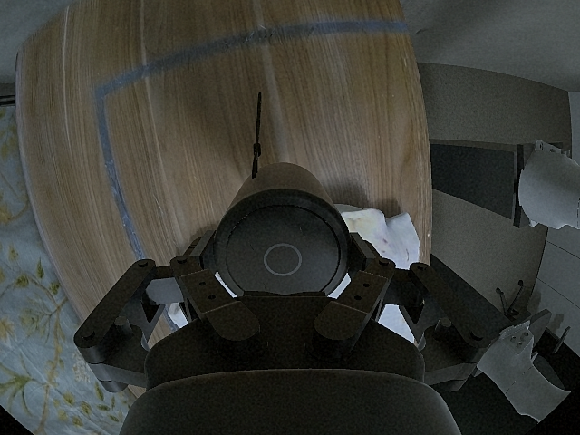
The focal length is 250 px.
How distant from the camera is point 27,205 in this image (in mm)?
313

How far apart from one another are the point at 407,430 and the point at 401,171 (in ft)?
1.178

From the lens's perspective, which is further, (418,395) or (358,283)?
(358,283)

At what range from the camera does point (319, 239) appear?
0.435 feet

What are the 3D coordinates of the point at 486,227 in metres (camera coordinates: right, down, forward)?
(1.360, 0.072, 1.362)

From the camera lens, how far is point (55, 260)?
1.133ft

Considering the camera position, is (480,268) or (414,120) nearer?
(414,120)

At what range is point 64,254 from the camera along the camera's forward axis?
0.343m

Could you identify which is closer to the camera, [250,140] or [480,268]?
[250,140]

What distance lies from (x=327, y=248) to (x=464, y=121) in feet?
5.067

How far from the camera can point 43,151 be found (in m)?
0.284

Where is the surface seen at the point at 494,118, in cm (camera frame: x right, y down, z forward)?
(131.9, -64.0, 114.3)

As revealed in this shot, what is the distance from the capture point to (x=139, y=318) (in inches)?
3.16

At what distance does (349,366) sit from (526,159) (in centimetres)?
53.4

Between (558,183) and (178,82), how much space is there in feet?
2.073

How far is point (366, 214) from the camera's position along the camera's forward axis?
283 millimetres

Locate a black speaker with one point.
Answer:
[281, 203]

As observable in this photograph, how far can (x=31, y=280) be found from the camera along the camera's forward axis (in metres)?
0.291
